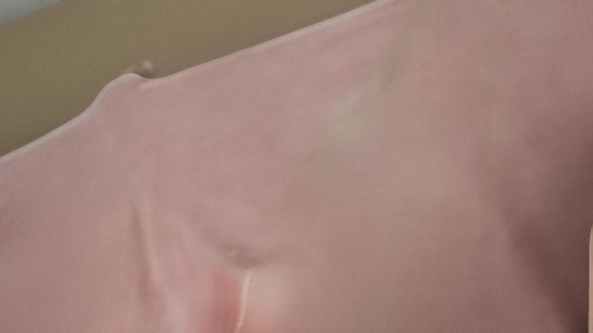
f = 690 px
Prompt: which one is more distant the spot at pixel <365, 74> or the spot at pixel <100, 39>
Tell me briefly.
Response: I'd go with the spot at pixel <100, 39>.

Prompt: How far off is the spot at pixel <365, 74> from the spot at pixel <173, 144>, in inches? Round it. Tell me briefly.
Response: Looks like 5in.

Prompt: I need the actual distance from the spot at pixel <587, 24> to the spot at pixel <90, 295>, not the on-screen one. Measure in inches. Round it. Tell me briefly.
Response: The distance is about 13in.

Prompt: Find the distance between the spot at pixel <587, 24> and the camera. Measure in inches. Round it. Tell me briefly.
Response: It's about 16in away.

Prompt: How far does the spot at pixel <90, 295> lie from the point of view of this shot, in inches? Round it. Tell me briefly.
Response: Depth: 16in.

